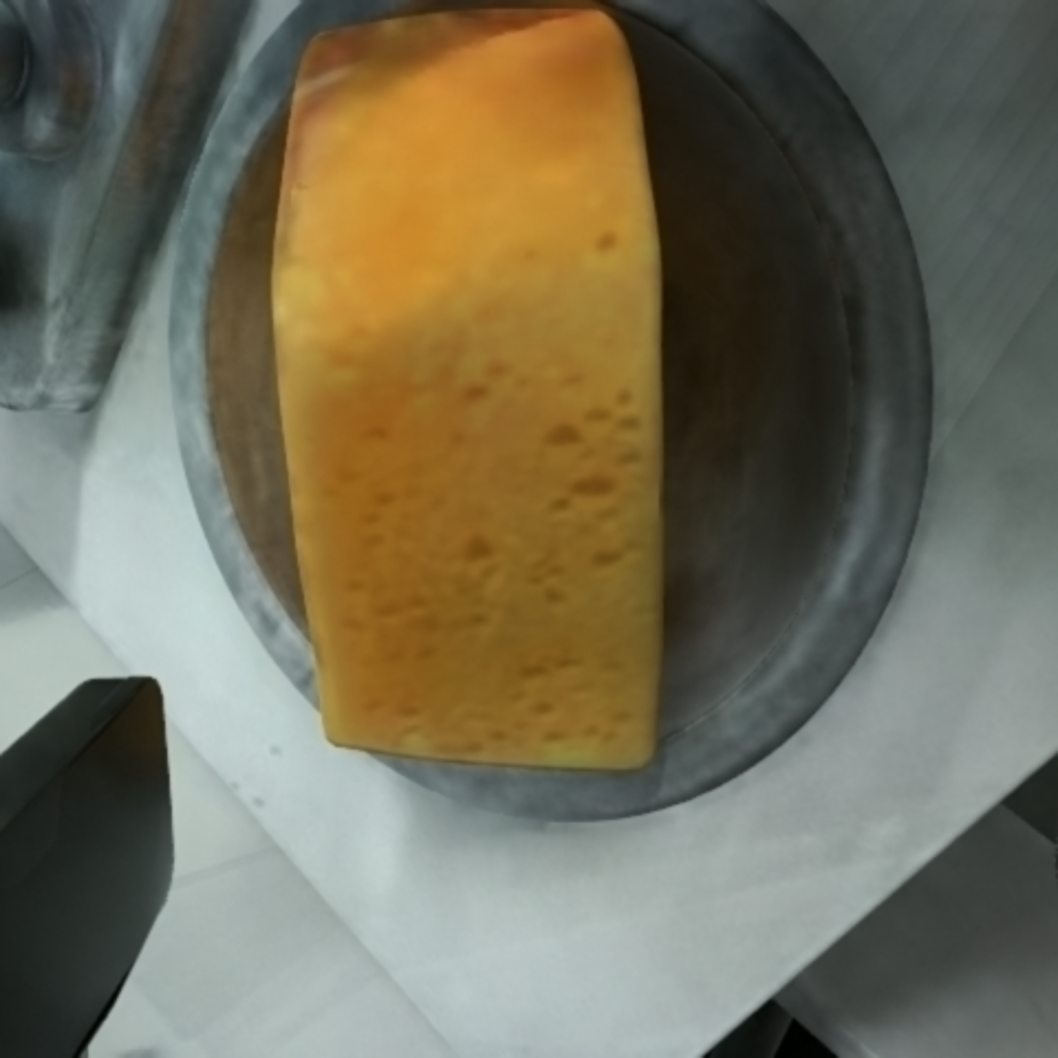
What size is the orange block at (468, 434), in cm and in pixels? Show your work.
True span ≈ 11.8 cm
Edge pixels: (462, 11), (473, 764)
Apparent span = √((473 − 462)² + (764 − 11)²) = 753 px
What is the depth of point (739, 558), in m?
0.224
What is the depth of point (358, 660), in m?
0.174
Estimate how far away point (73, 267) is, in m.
0.234
